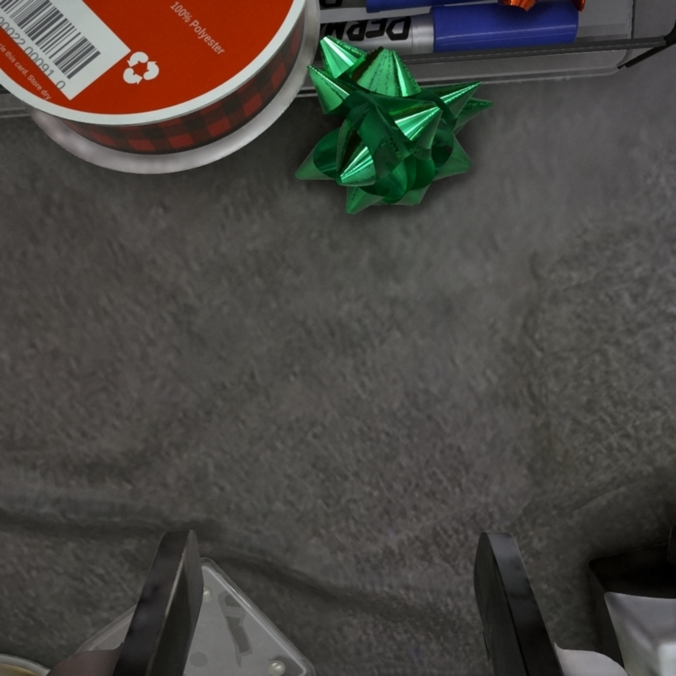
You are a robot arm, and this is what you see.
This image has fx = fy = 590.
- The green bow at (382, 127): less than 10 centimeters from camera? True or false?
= False.
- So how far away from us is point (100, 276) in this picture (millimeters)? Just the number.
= 236
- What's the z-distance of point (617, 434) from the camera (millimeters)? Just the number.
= 250
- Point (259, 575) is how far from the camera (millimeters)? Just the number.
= 267
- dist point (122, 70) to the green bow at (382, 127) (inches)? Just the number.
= 3.4
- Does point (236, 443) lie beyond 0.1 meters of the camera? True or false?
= True.
